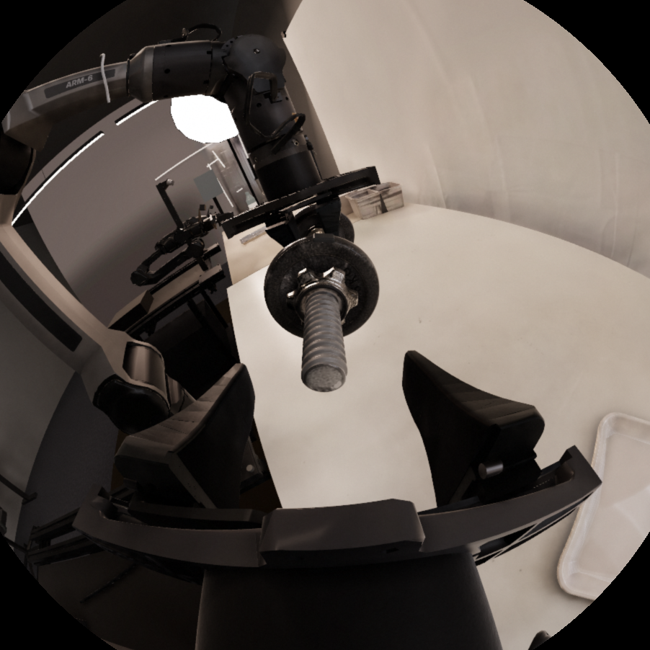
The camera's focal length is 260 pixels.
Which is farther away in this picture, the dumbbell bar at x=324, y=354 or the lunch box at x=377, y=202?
the lunch box
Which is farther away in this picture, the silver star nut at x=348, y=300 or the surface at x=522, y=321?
the surface at x=522, y=321
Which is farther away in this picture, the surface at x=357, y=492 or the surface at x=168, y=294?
the surface at x=168, y=294
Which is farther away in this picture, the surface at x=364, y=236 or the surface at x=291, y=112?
the surface at x=364, y=236
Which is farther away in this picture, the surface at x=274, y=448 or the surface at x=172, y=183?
the surface at x=172, y=183
